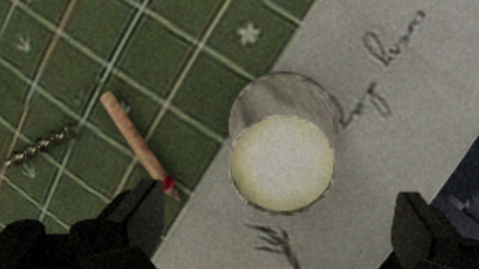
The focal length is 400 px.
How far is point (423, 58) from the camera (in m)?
0.260
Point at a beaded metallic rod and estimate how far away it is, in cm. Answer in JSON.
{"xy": [33, 148], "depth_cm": 27.8}
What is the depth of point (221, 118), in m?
0.274
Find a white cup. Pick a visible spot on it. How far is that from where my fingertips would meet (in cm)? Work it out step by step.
Where the fingertips would meet: at (279, 205), depth: about 14.7 cm
White cup: at (266, 148), depth: about 19.3 cm
Forward = object depth - fingertip depth = 19.3 - 14.7 = 4.6 cm
Right of the fingertips: about -0.5 cm
Down from the fingertips: about -1.6 cm
Distance = sqrt(forward^2 + right^2 + down^2) = sqrt(4.6^2 + (-0.5)^2 + (-1.6)^2) = 4.9 cm
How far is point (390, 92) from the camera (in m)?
0.265
